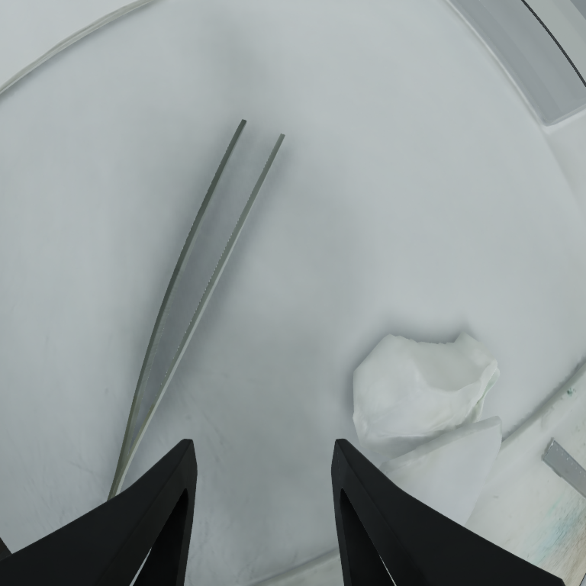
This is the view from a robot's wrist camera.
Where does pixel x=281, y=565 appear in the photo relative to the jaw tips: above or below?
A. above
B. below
B. below
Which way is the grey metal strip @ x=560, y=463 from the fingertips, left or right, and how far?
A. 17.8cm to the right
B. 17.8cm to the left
A. 17.8cm to the right
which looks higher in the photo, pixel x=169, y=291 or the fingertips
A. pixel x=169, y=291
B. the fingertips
A. pixel x=169, y=291
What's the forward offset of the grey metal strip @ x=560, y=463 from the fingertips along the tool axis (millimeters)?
29mm
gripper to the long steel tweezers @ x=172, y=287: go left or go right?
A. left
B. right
A. left
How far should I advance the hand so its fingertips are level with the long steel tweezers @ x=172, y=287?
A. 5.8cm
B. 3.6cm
A. 5.8cm
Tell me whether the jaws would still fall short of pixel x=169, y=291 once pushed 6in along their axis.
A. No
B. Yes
A. No
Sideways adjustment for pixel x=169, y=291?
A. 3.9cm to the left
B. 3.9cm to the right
A. 3.9cm to the left
